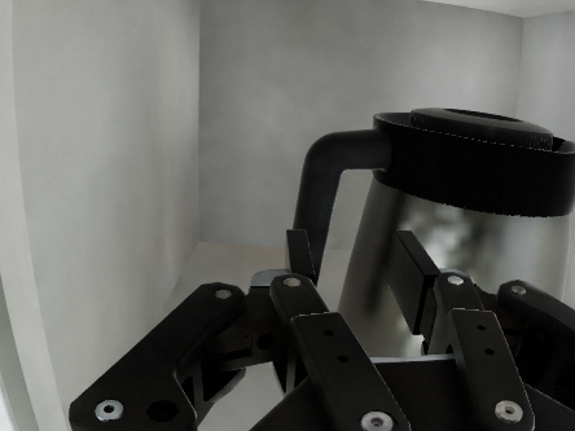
planar end effector move to the spot at pixel x=398, y=325:
right 44 mm, down 66 mm
planar end effector move to the spot at pixel x=451, y=79:
right 172 mm, up 46 mm
distance from fingertips to the spot at pixel x=460, y=215:
82 mm
fingertip plane to the spot at pixel x=451, y=79:
332 mm
fingertip approach offset of the spot at pixel x=398, y=325:
50 mm
